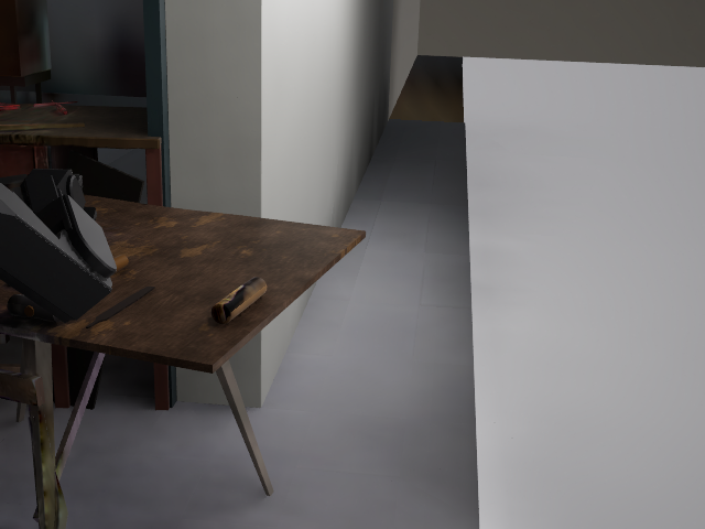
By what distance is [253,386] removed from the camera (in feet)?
8.348

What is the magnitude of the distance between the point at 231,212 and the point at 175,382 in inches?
20.63

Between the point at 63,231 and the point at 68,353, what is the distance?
133.7cm

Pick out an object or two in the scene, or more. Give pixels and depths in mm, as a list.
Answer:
- dark flat metal file (111, 312): 1564 mm

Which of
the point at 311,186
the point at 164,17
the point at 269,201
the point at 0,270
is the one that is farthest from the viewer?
the point at 311,186

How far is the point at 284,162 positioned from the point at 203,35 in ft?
1.714

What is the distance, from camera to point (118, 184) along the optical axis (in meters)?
2.317

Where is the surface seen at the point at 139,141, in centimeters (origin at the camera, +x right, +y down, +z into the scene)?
(-52.5, -30.3, 228.4)

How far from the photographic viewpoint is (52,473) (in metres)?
1.613

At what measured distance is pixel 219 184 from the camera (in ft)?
7.794

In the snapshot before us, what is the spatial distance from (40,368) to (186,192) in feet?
2.887

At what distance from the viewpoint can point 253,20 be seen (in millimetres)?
2237

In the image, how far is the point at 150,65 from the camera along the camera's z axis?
2259mm

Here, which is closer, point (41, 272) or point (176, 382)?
point (41, 272)

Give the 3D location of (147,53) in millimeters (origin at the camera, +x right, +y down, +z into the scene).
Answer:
(-498, -512, 2250)

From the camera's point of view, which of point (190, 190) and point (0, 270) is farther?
point (190, 190)

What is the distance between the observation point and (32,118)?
250.1 centimetres

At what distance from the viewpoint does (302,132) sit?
2.969 metres
